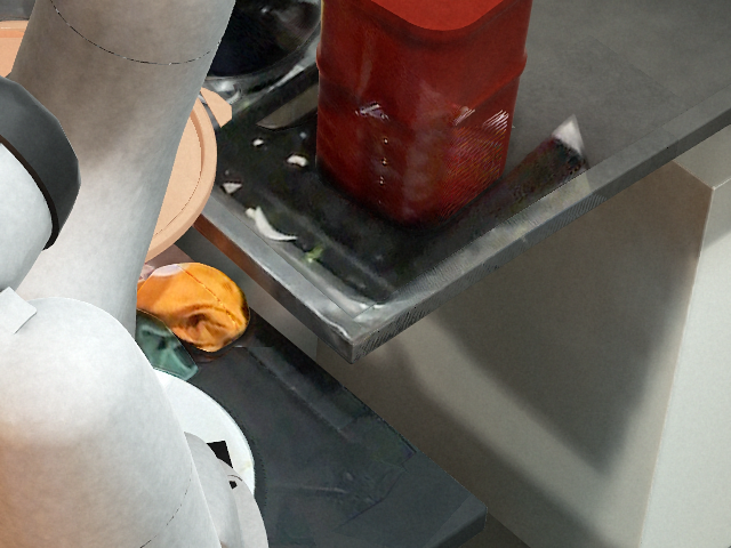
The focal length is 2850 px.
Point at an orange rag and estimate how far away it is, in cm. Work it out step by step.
Position in the image: (169, 290)
Edges: (153, 272), (243, 333)
Apparent size = sqrt((243 - 153)^2 + (333 - 272)^2) = 109 px
Real size: about 9.6 cm
Depth = focal length * real size / apparent size = 2850 * 9.6 / 109 = 251.0 cm
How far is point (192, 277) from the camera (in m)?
2.467
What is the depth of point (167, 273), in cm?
247.2
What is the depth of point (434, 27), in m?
2.240
